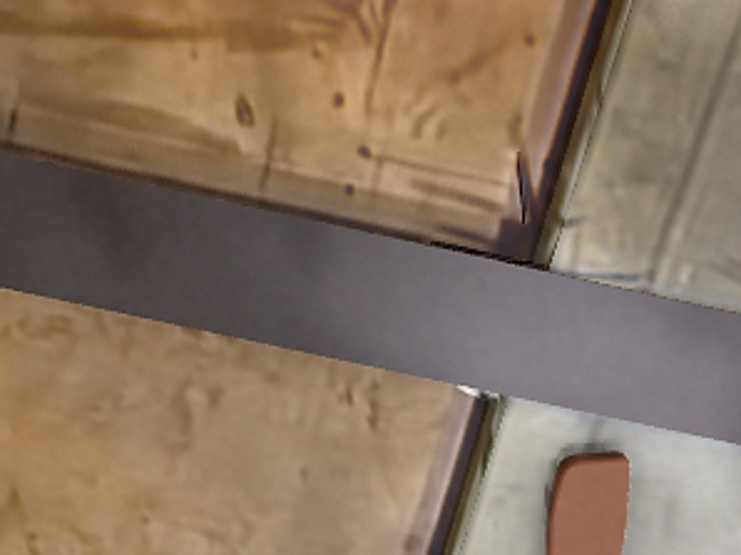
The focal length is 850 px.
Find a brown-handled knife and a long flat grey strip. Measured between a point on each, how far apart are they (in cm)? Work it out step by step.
Brown-handled knife: at (600, 484), depth ≈ 31.3 cm
Long flat grey strip: at (662, 384), depth ≈ 30.7 cm
Gap across the image ≈ 4.2 cm
Depth gap = 31.3 - 30.7 = 0.6 cm
Distance = sqrt(gap across the image^2 + depth gap^2) = sqrt(4.2^2 + 0.6^2) = 4.2 cm
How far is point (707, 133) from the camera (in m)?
0.283
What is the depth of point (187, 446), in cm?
34.8
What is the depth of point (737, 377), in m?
0.306
